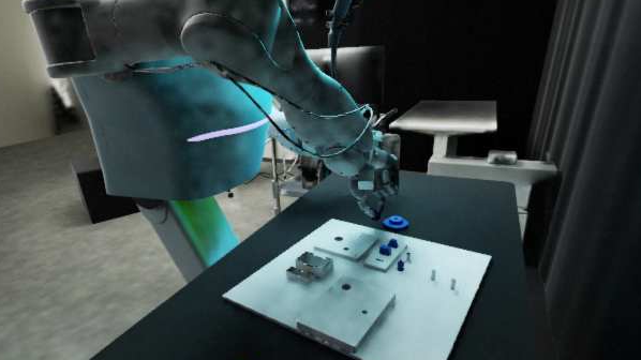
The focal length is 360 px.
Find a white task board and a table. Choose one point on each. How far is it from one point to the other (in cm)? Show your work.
White task board: pixel (357, 309), depth ≈ 58.7 cm
Table: pixel (444, 129), depth ≈ 210.8 cm
Gap in the image plane ≈ 95.5 cm
Depth gap = 210.8 - 58.7 = 152.1 cm
Distance = sqrt(gap in the image plane^2 + depth gap^2) = sqrt(95.5^2 + 152.1^2) = 179.6 cm
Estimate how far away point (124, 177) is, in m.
0.792
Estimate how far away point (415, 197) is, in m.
1.071
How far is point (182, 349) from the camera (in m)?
0.550
